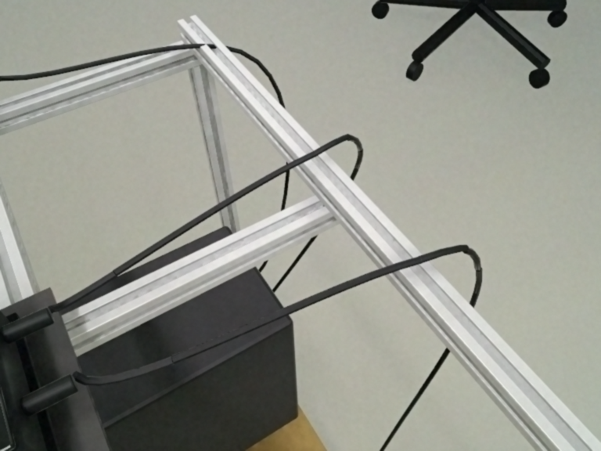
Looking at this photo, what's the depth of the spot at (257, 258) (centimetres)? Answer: Around 35.7 centimeters
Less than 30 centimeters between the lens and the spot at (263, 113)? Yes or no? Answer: No
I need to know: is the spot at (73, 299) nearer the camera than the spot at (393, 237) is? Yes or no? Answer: Yes
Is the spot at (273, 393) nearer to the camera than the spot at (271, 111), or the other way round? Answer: The spot at (271, 111)
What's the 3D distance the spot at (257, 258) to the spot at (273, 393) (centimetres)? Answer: Around 35.6 centimeters
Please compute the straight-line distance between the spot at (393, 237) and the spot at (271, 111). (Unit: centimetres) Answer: Around 15.4 centimeters
